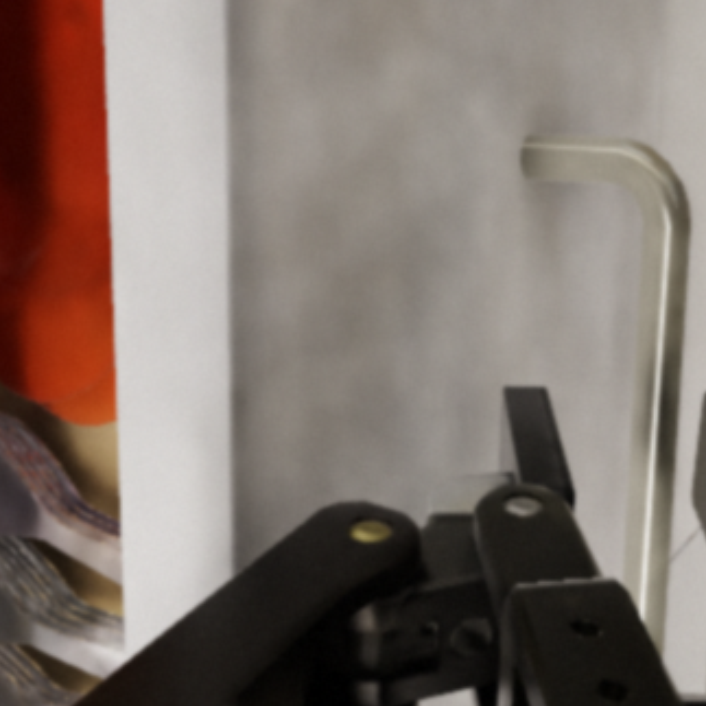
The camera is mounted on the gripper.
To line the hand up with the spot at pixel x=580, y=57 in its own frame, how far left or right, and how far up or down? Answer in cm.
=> Left 0.2 cm; up 5.7 cm.
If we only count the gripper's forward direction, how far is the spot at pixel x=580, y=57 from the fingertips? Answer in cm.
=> 5.7 cm.
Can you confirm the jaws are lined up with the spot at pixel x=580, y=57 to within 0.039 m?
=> No.
